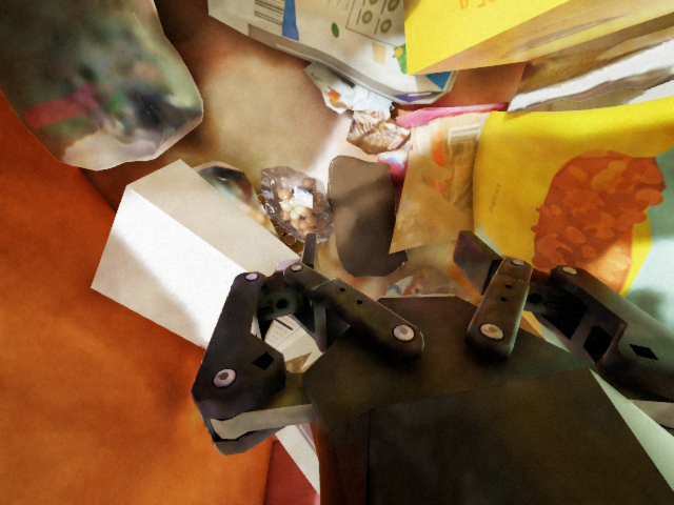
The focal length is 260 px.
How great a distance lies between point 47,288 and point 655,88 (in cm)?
39.5

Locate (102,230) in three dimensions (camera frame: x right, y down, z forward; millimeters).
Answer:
(-199, -18, 219)

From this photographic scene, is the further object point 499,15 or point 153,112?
point 153,112

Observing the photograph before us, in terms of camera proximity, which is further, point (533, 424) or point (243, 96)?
point (243, 96)

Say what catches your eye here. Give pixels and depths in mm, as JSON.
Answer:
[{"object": "tan flat packet", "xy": [445, 215], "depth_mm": 236}, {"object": "pink flat packet", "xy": [425, 115], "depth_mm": 207}, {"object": "brown crumpled wrapper", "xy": [369, 132], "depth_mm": 192}, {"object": "crumpled white wrapper", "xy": [331, 83], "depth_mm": 173}]

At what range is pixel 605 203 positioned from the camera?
0.395 feet

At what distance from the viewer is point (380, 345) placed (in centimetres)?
7.4

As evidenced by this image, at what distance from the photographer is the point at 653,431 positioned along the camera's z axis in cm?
3.6

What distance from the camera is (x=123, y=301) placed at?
19.6cm

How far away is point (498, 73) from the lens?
0.656 ft

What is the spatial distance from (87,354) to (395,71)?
0.287 meters

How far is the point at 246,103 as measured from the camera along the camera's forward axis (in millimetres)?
200

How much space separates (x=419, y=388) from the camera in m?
0.066

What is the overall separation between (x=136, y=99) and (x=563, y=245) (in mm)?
257

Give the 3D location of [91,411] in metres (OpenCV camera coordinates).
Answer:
(-0.173, 0.112, 0.181)

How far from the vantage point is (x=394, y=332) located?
0.242ft

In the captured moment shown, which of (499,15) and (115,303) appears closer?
(499,15)

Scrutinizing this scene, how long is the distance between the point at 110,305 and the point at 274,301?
0.190m
